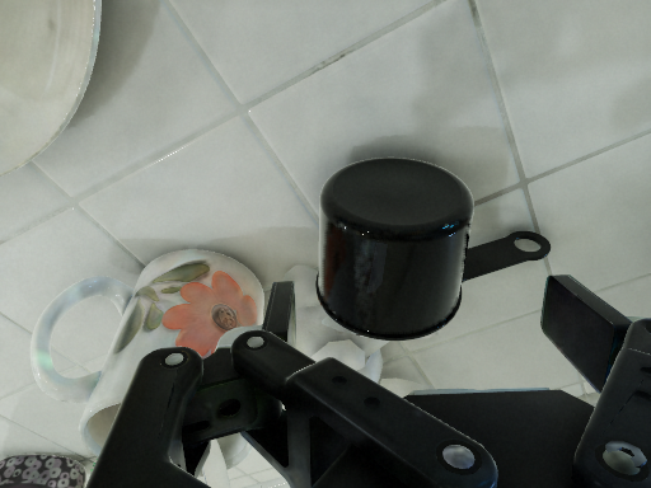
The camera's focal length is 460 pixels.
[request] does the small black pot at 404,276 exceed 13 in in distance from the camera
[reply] No.
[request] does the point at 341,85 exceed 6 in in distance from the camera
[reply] Yes.
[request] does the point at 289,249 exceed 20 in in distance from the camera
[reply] No.
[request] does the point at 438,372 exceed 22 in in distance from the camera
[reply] No.
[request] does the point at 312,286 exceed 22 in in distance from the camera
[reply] No.
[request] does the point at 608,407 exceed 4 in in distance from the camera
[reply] No.
